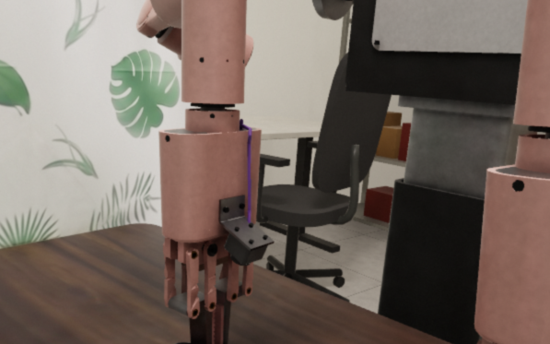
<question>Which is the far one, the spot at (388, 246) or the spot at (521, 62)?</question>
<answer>spot at (388, 246)</answer>
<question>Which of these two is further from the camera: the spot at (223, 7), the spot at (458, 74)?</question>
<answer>spot at (458, 74)</answer>
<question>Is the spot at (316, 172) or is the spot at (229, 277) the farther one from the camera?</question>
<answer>spot at (316, 172)</answer>
